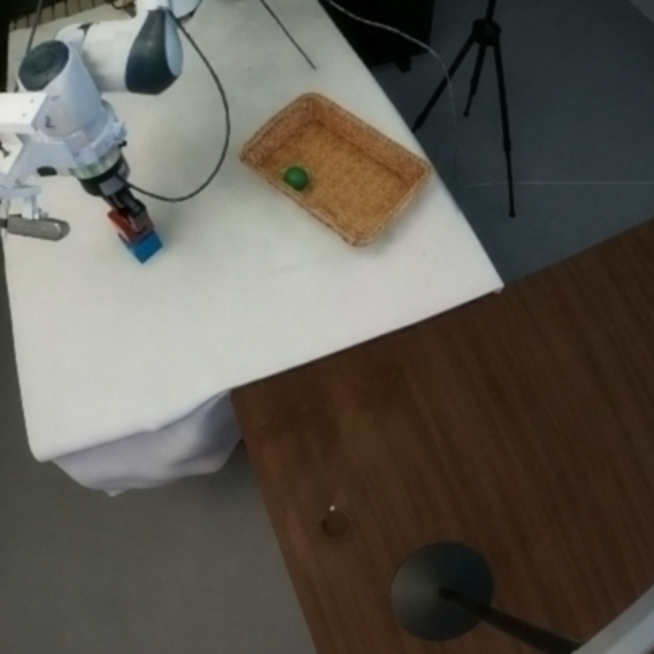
For this image, is the brown wicker basket at column 360, row 197 less than 200 centimetres away from the camera?
Answer:
Yep.
From where the camera is, is the point at column 474, row 192 the more distant one compared to the point at column 509, row 297?
Answer:
Yep.
From where this photo was taken, how far away is the point at column 461, row 369, in cm? Round it. Say it as you would aloud.
Answer:
Eighty-five centimetres.
